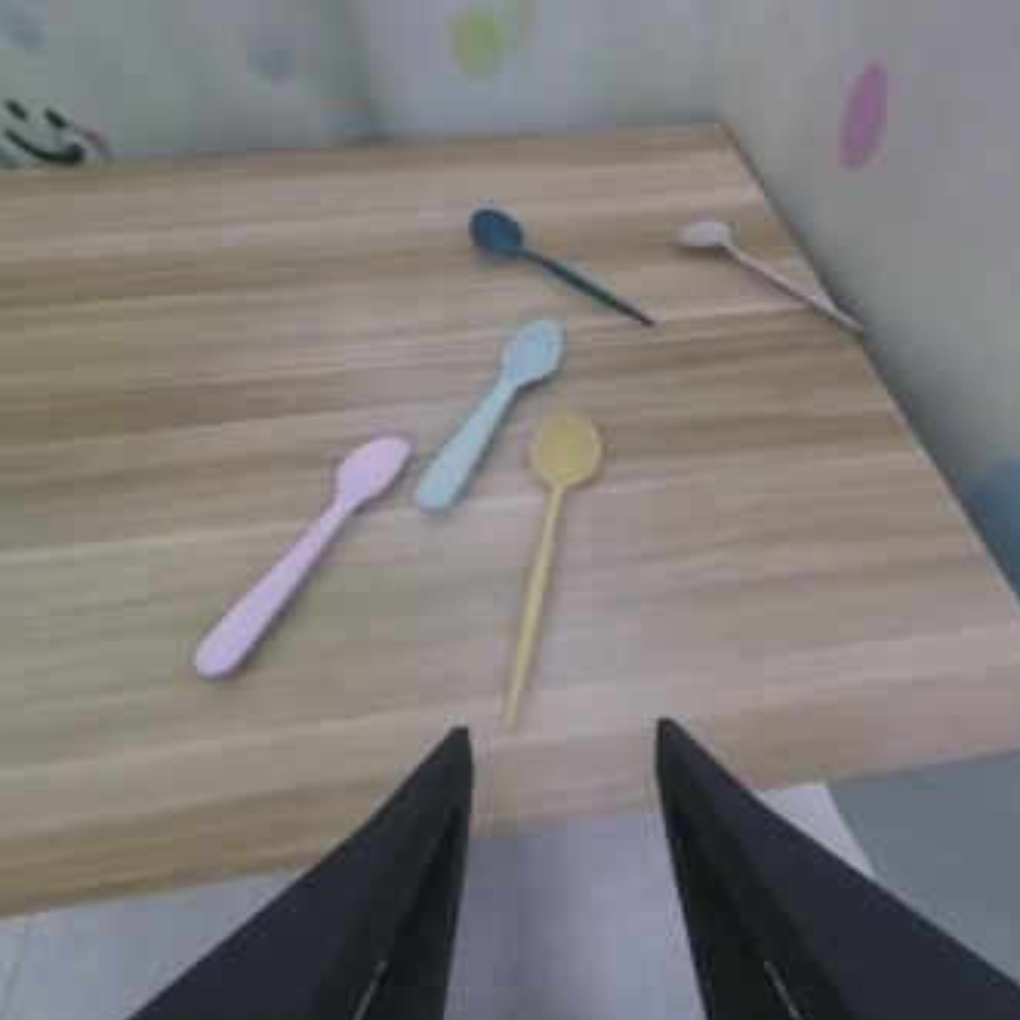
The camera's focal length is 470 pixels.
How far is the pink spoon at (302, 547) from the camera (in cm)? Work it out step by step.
Physical size ≈ 15.1 cm
Opposite edges: (200, 671), (395, 437)
Size in the image = sqrt((395 - 200)^2 + (671 - 437)^2) = 305 px
Depth = focal length * physical size / size in the image = 470 * 15.1 / 305 = 23.3 cm
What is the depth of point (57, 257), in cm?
38.1
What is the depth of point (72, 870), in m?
0.188
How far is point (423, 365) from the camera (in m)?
0.323
